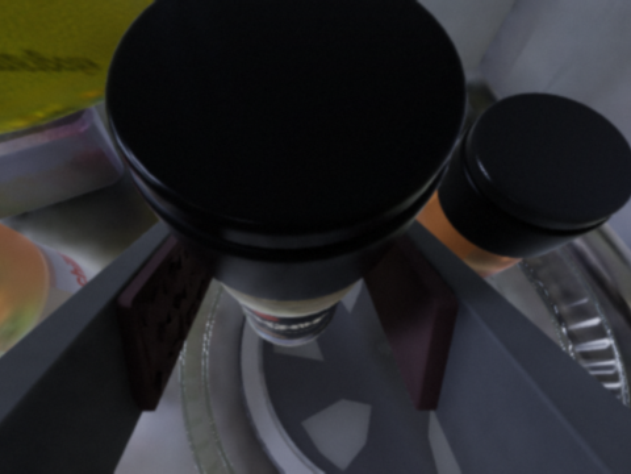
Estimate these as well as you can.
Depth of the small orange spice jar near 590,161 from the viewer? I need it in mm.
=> 88 millimetres
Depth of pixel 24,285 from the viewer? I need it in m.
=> 0.108 metres
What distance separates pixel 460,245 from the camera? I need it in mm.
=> 112 millimetres
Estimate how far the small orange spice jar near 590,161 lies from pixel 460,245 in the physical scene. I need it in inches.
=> 1.5 inches
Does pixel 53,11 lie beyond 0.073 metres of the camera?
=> Yes
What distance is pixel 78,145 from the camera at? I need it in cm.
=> 17.6 centimetres
